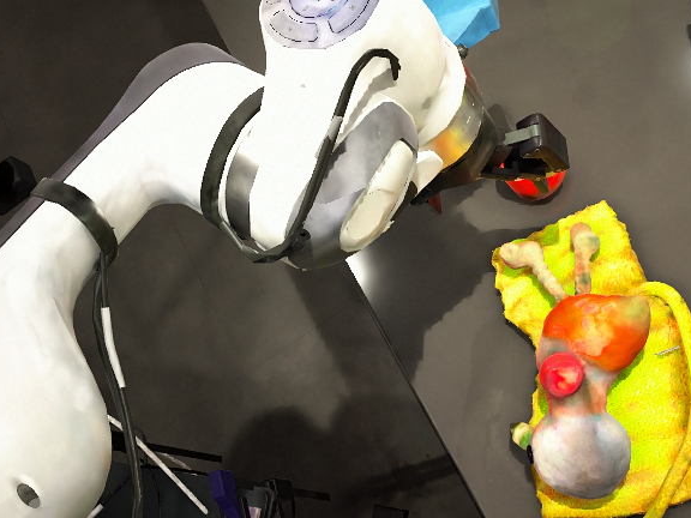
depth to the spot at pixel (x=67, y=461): 47 centimetres
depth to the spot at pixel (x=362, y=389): 199 centimetres
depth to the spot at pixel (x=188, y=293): 220 centimetres
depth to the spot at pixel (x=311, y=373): 204 centimetres
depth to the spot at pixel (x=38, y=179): 246 centimetres
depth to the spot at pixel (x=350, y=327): 203 centimetres
